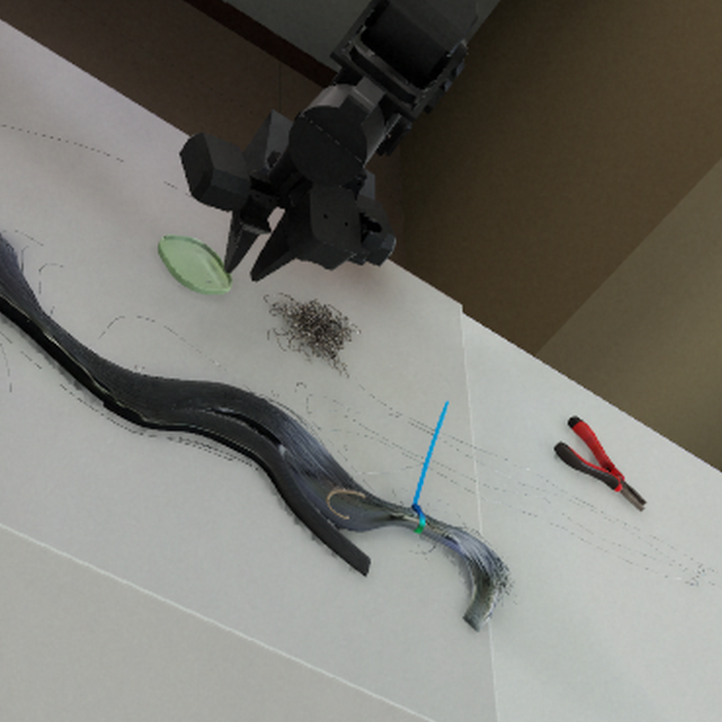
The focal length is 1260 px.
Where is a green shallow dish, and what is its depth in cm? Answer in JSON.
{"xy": [192, 260], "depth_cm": 108.5}
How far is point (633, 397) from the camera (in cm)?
239.5
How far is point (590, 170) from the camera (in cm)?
247.6
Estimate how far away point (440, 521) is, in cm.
103.6
